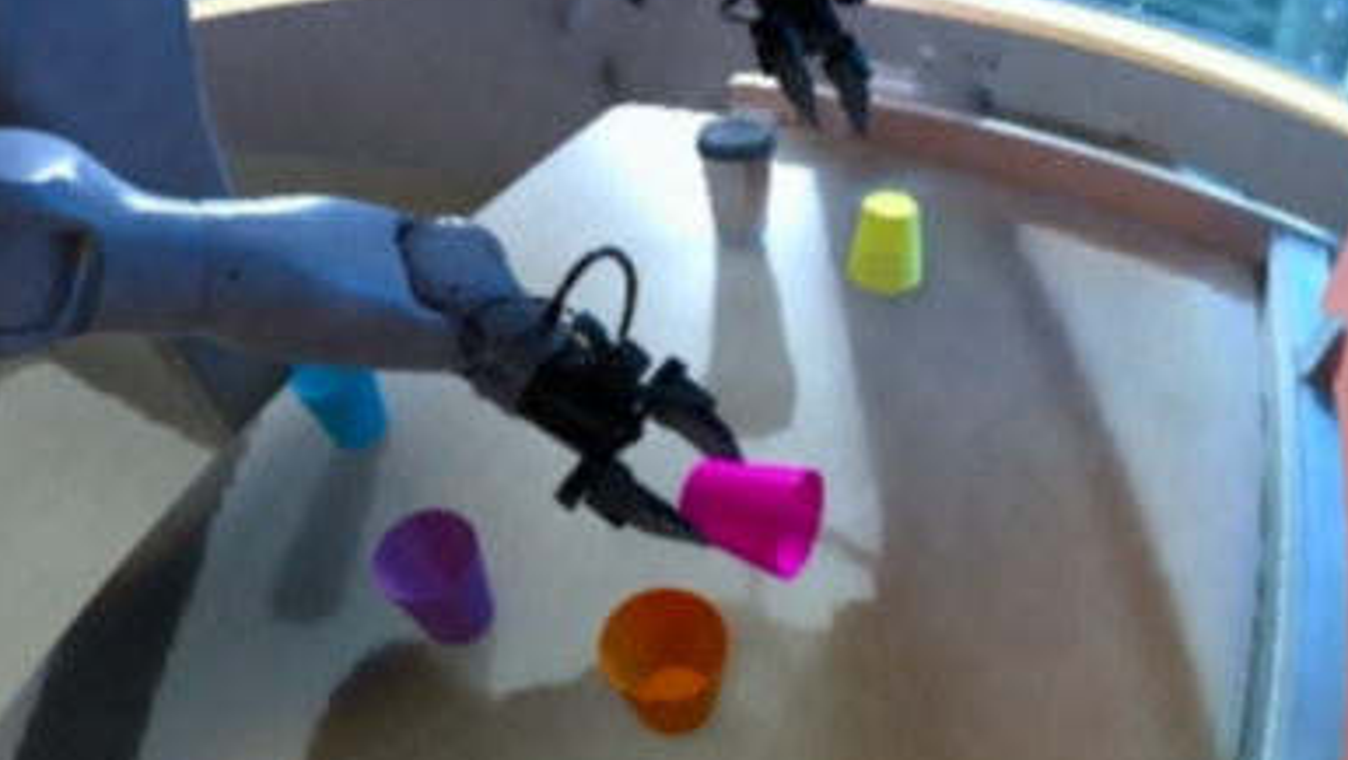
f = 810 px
Question: From where this photo was taken, how far away is the orange plastic cup at (642, 639)? Use cm. Just the number.
Answer: 51.8

Question: Estimate the true distance between the orange plastic cup at (642, 639) and the yellow plastic cup at (891, 239). Use cm. Just the number.
Answer: 46.6

Question: Which sits in front relative to the camera, the purple plastic cup at (435, 558) or the coffee cup at (737, 201)?
Answer: purple plastic cup

Question: Width of the purple plastic cup at (435, 558) greater than 5 cm?
Answer: Yep.

Question: Would the pink plastic cup at (758, 502) make it through a 4 cm-wide passage?
Answer: Nope.

